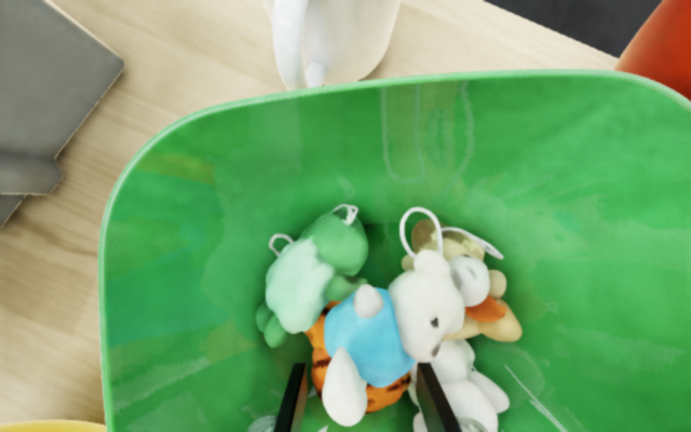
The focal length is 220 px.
What distance is there between the plush toy located at (409, 309) and the green plush turtle located at (324, 271)? 4.2 centimeters
What distance is there between the spot at (458, 132) and the spot at (390, 256)? 8.4 centimeters
What distance is there between the spot at (165, 247) and the spot at (156, 178)? 2.6 centimeters
What distance is there between the spot at (156, 107) and the spot at (141, 239)? 12.6 centimeters
Is it the case that the green plush turtle located at (324, 271) is closer to the camera than the spot at (390, 256)? Reply YES or NO. YES
